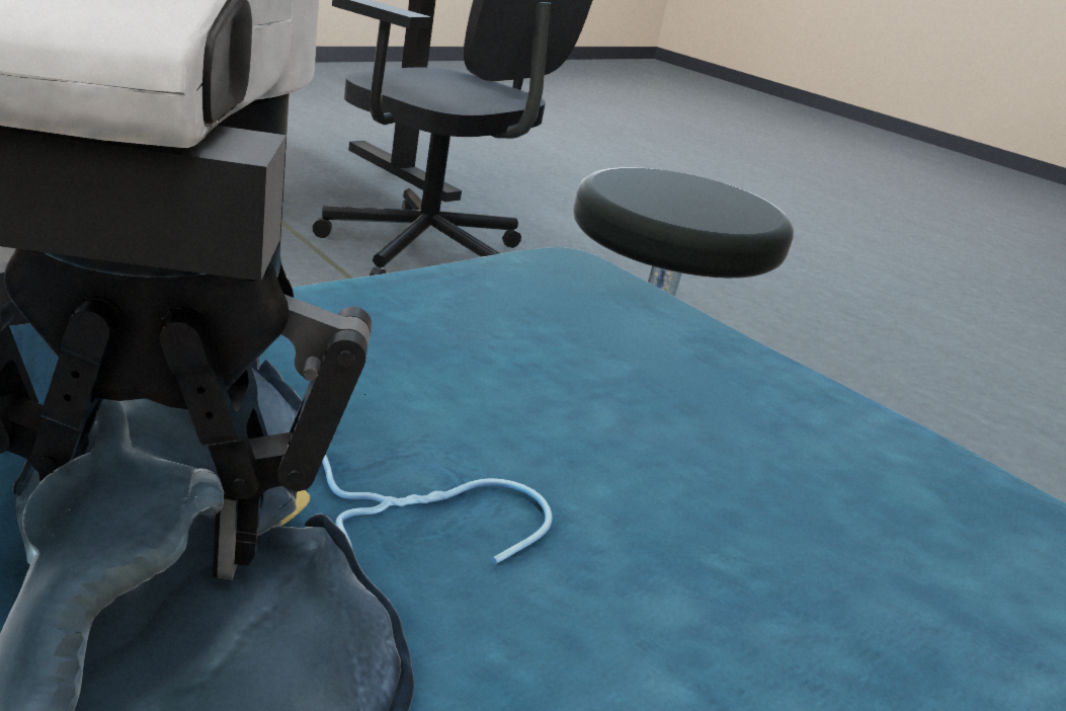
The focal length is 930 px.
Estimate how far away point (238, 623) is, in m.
0.323
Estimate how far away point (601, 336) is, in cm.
64.1
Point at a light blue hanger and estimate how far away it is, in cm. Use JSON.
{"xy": [528, 490], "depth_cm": 46.0}
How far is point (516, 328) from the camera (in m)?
0.634
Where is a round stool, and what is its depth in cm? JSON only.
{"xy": [749, 227], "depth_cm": 132.9}
